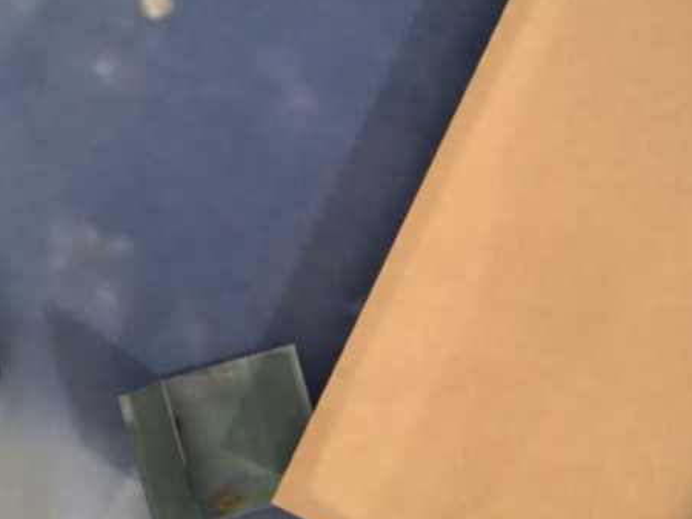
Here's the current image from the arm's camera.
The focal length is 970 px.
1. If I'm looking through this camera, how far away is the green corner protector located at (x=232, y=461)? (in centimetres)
28.9
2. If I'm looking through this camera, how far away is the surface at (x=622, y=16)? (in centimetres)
26.4
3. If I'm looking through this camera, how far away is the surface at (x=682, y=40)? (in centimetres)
26.2
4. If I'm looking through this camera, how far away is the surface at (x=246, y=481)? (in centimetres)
28.8
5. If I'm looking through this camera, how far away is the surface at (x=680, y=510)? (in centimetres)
25.5
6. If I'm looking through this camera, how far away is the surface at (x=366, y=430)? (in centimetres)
26.4
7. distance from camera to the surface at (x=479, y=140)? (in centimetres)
26.5
